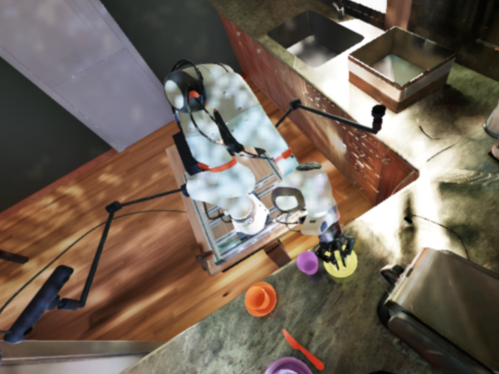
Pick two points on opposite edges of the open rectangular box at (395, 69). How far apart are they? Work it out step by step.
Real size ~ 48.5 cm
Edges: (352, 51), (439, 88)
Apparent size = sqrt((439 - 352)**2 + (88 - 51)**2) = 95 px
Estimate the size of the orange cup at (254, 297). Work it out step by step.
Real size ~ 8.8 cm
Edges: (244, 297), (269, 297)
Apparent size = 269 - 244 = 25 px
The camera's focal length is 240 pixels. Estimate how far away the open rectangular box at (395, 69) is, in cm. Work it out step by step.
Distance = focal length * real size / apparent size = 240 * 48.5 / 95 = 122.5 cm
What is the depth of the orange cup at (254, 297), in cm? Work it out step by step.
Distance = focal length * real size / apparent size = 240 * 8.8 / 25 = 84.5 cm
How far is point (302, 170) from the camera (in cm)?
63.8
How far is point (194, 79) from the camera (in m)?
0.606
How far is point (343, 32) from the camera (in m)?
1.753
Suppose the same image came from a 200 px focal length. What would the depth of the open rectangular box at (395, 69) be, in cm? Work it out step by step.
Distance = focal length * real size / apparent size = 200 * 48.5 / 95 = 102.1 cm
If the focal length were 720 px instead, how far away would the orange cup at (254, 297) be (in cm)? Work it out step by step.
Distance = focal length * real size / apparent size = 720 * 8.8 / 25 = 253.4 cm
